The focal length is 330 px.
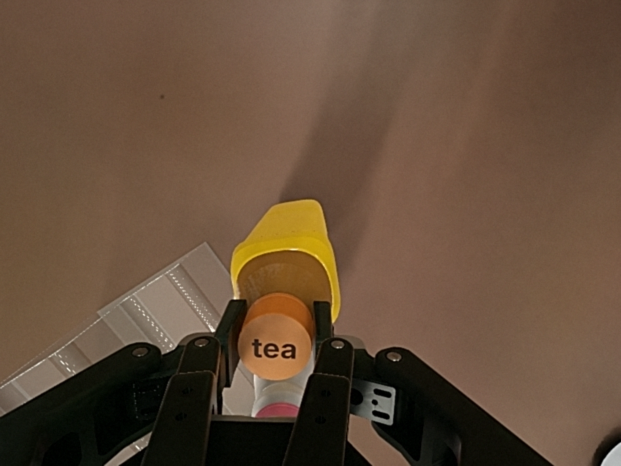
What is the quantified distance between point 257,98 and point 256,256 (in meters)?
0.231

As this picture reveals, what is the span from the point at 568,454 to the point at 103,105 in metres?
0.725

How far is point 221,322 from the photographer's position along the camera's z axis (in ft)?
0.443

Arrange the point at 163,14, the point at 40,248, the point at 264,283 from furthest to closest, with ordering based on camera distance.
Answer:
the point at 40,248, the point at 163,14, the point at 264,283

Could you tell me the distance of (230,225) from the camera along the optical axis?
0.384 m

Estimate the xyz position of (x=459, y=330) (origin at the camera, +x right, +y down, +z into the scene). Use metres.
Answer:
(0.184, 0.120, 0.412)

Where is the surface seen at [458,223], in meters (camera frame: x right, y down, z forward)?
(0.168, -0.011, 0.380)

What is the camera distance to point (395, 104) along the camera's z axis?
350 millimetres

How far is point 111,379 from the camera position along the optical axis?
0.096 m

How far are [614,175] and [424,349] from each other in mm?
287

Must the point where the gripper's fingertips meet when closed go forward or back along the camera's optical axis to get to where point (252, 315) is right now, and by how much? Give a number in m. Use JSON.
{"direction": "back", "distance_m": 0.026}

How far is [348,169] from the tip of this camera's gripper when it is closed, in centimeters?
24.0

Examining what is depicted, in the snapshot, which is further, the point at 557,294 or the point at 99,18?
the point at 557,294

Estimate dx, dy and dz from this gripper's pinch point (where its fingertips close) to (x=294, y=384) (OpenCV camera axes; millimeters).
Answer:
(4, 62, 68)

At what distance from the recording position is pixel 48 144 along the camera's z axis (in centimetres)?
36.5

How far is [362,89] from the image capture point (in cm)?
34.7

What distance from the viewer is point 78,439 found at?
8.9 cm

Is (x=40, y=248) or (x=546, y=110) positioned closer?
(x=546, y=110)

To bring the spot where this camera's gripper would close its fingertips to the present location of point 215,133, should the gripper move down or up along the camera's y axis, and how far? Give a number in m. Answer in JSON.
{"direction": "up", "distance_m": 0.149}

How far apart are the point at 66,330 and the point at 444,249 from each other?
47.5cm

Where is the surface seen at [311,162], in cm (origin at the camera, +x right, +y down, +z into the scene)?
(0.1, -7.7, 36.5)

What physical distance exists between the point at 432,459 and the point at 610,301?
1.479 feet

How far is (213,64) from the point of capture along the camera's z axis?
34.3 centimetres

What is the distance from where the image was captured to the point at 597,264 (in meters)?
0.389

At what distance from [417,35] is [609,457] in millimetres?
567

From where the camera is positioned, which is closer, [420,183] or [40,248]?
[420,183]

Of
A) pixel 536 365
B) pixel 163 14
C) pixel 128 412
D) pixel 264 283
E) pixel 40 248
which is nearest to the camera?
pixel 128 412
